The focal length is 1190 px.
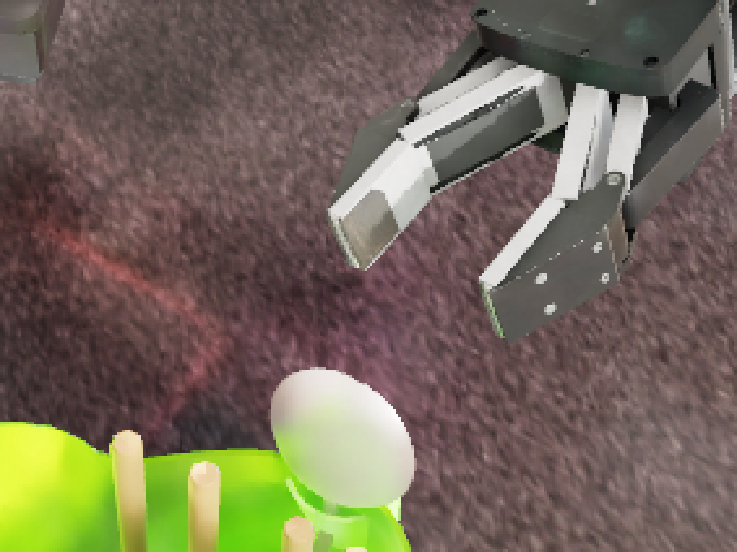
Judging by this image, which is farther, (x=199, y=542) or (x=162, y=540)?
(x=162, y=540)

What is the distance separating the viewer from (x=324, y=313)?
0.543 metres

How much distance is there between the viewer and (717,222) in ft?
1.824

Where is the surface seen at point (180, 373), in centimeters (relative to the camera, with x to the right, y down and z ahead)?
(-8.3, 4.3, 53.2)

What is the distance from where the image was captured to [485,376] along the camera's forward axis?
52.5cm

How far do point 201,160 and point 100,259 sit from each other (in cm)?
7.0

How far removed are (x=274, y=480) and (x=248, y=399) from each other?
130 millimetres

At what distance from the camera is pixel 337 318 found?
1.775ft

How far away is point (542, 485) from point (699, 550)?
2.70 inches

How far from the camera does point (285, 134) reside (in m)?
0.589

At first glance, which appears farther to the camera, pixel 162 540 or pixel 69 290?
pixel 69 290

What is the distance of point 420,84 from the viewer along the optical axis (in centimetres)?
60.0

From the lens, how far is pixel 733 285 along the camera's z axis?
541 millimetres

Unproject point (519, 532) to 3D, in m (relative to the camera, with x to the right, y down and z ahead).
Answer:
(0.063, 0.106, 0.492)

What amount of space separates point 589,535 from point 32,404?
247 mm

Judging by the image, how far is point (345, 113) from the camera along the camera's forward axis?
594 mm

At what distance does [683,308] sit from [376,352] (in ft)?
0.464

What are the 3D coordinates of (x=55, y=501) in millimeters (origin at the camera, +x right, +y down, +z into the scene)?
(-82, 59, 318)

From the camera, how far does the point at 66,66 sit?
2.015 ft

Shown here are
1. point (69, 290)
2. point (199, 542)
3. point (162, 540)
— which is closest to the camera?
point (199, 542)

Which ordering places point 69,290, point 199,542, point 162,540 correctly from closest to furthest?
point 199,542, point 162,540, point 69,290

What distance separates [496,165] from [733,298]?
0.422ft
